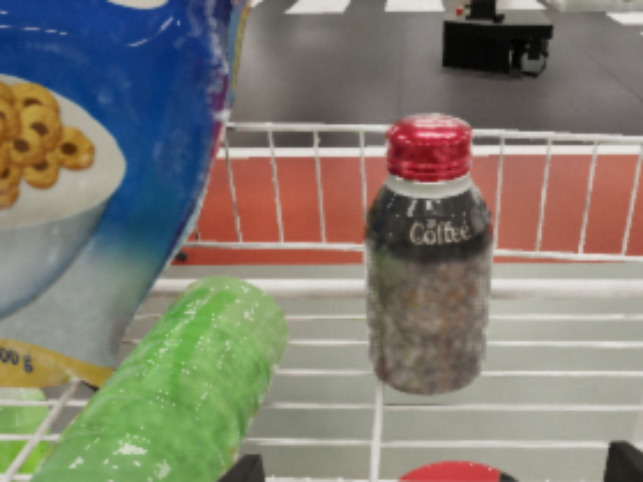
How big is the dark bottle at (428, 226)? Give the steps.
Real size ≈ 13.3 cm
Edges: (428, 113), (428, 396)
Size in the image = 396 - 113 = 283 px
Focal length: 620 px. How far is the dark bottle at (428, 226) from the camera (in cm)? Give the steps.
Distance from the camera = focal length * real size / size in the image = 620 * 13.3 / 283 = 29.1 cm
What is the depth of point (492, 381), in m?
1.27
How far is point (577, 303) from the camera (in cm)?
151.3
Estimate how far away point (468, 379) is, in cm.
30.5
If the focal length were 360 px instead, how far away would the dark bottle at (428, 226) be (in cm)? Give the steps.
Distance from the camera = focal length * real size / size in the image = 360 * 13.3 / 283 = 16.9 cm
